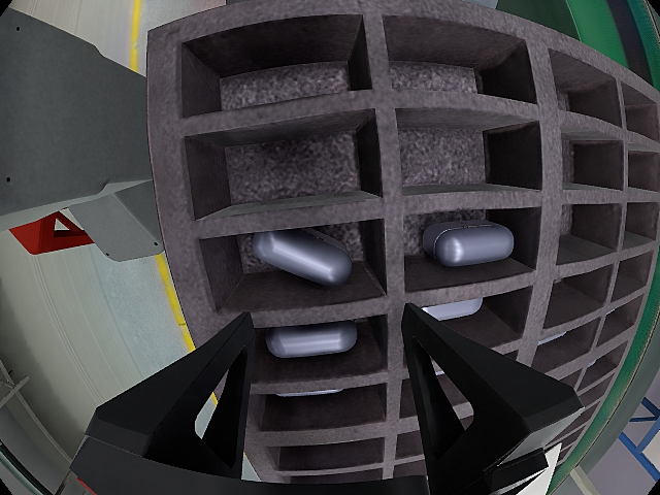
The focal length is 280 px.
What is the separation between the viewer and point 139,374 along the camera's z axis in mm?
1131

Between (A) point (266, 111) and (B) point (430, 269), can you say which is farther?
(B) point (430, 269)

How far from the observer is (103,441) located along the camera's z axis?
3.2cm

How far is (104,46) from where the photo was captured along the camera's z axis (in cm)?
70.6

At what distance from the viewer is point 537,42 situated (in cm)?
10.0

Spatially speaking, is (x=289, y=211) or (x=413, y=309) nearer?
(x=413, y=309)

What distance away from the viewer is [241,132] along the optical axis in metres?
0.123

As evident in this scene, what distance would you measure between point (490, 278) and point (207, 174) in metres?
0.170

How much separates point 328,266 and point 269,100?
11.6 cm

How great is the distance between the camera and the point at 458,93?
11.0 centimetres

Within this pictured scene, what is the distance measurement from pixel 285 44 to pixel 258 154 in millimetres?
74

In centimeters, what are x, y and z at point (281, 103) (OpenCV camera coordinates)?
(-2.2, -6.3, 10.9)

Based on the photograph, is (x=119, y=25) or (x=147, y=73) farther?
(x=119, y=25)

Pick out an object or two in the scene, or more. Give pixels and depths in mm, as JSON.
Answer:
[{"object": "earbud case", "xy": [441, 244], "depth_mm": 155}]

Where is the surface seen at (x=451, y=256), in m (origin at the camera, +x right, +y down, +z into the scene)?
(0.071, 0.005, 0.152)

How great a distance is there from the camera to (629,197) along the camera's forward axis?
0.128 metres

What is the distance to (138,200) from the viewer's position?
1.736 feet

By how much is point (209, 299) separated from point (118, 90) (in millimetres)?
313
